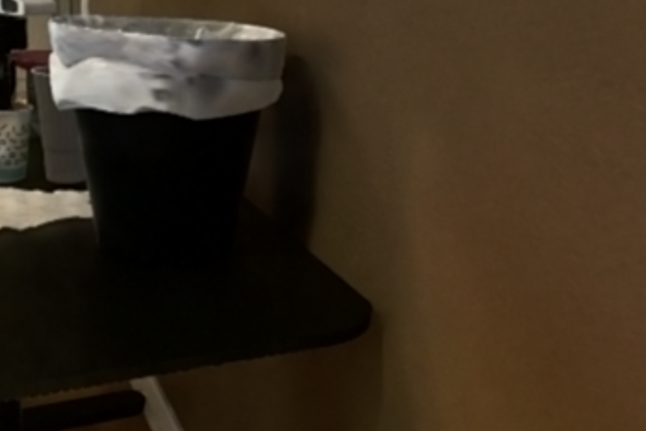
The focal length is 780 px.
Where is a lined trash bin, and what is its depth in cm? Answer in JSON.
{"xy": [91, 64], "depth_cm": 83.1}
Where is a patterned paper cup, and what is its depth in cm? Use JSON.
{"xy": [8, 166], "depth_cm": 121.0}
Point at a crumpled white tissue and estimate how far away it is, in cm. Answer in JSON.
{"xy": [17, 214], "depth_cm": 106.6}
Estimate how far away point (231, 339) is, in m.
0.78
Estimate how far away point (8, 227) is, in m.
1.03
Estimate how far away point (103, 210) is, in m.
0.94
